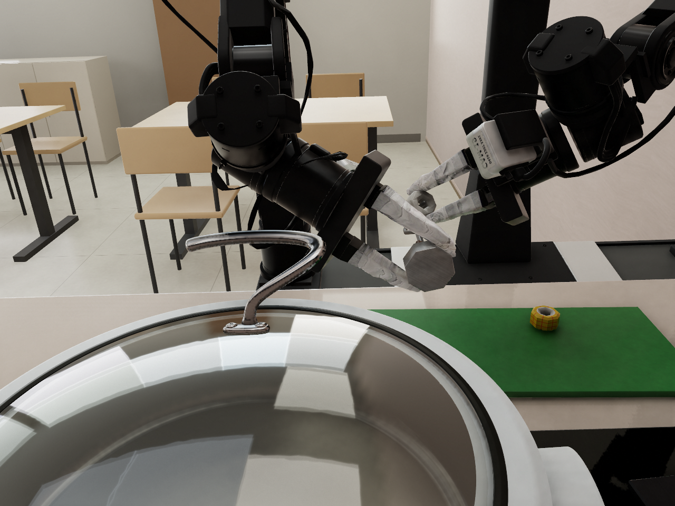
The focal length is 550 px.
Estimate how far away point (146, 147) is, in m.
2.289
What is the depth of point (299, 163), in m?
0.450
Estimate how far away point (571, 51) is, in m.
0.413
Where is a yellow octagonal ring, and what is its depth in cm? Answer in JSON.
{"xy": [550, 318], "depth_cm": 58.3}
